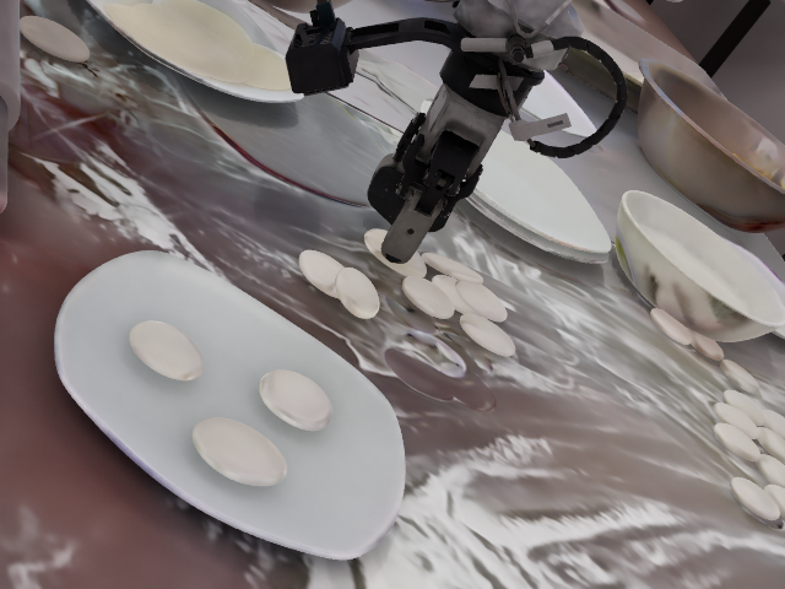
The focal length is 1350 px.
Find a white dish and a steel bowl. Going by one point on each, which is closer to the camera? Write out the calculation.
White dish: at (726, 313), depth ≈ 111.5 cm
Steel bowl: at (721, 183), depth ≈ 148.0 cm
Comparison: 111.5 < 148.0
Closer to the camera: white dish
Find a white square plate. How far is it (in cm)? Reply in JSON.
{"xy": [214, 84], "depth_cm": 92.6}
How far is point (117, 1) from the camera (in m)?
0.981
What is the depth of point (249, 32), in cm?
106.9
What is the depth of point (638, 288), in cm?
115.9
